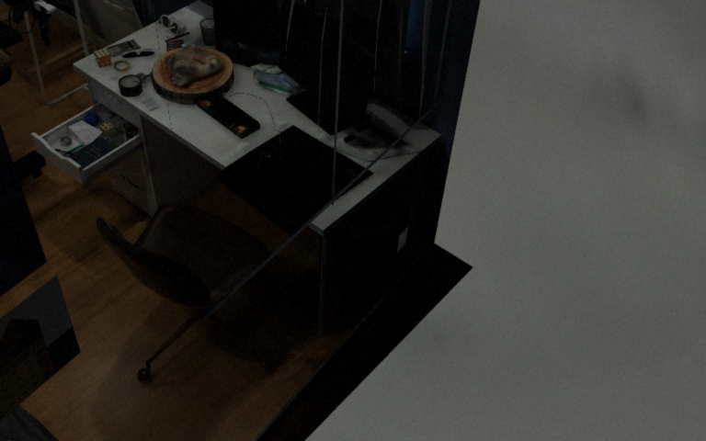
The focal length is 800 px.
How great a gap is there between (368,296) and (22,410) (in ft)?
5.047

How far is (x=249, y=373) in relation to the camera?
336.6 centimetres

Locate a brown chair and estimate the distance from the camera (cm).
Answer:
(239,256), 319.0 cm

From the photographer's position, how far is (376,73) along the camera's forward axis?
3311mm

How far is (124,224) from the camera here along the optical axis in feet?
12.827

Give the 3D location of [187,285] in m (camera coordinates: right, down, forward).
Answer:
(-0.597, 0.233, 2.866)

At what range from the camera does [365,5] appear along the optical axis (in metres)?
3.096

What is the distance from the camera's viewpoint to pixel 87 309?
3550 mm

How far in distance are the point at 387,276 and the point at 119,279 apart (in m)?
1.244

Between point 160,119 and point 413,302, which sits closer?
point 160,119

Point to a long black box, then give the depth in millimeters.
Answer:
[246, 122], 3286 millimeters

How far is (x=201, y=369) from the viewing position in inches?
132.52

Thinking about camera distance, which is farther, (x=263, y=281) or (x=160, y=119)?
(x=263, y=281)

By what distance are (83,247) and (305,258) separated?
1.059 meters

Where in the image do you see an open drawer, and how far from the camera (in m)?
[123, 152], 3.492 m

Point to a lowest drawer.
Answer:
(147,199)

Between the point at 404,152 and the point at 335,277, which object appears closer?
the point at 404,152

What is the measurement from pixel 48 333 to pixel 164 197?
2.185 metres

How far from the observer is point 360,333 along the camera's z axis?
11.465 ft

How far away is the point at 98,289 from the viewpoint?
3627mm

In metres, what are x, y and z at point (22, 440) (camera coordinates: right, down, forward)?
(-0.970, 0.646, 2.338)
